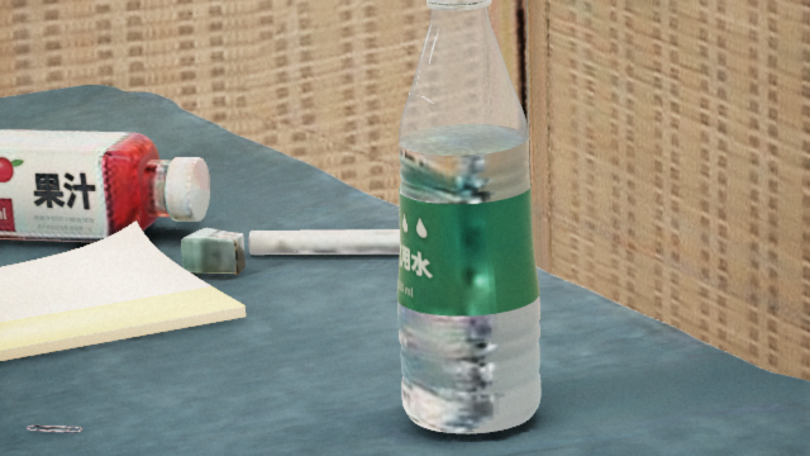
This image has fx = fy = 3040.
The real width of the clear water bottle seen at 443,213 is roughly 0.06 metres.
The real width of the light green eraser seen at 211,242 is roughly 0.04 metres.
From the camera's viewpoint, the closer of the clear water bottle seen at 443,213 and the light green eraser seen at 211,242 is the clear water bottle.
